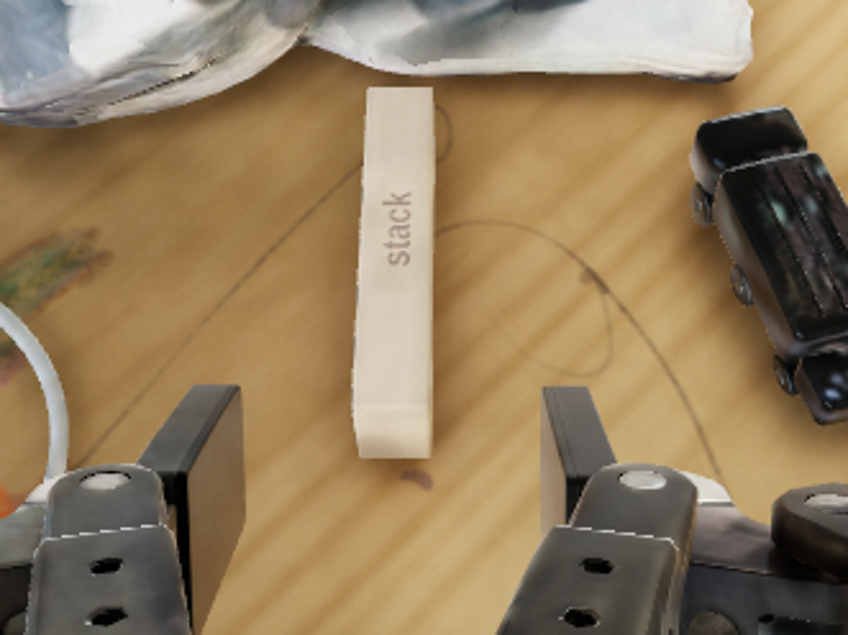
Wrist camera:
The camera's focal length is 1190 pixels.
Give me a length estimate for the wooden block.
~7.8 cm

Estimate the distance that separates the black toy vehicle at (841, 280) and the white charging cable at (34, 346).
~16.3 cm

